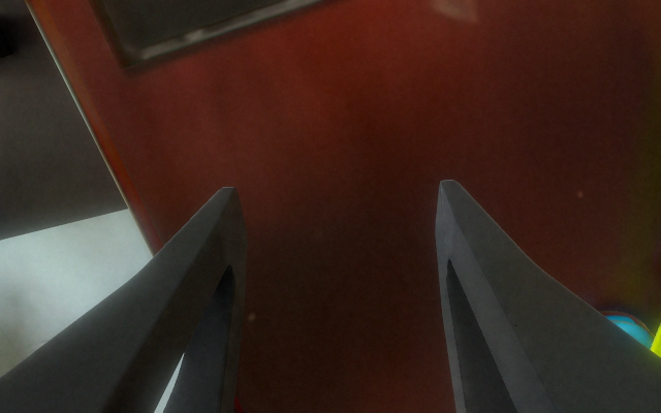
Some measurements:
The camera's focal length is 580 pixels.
What side-to-side motion aligns the claw with the spot at (374,214) (millimetres)? -> Right by 14 mm
Lateral shift needed to align the end effector with the spot at (659,215) (millimetres)? -> Right by 116 mm
left or right for the spot at (384,296) -> Right
how far ahead along the gripper direction is the spot at (374,214)
[millimetres] -> Approximately 69 mm
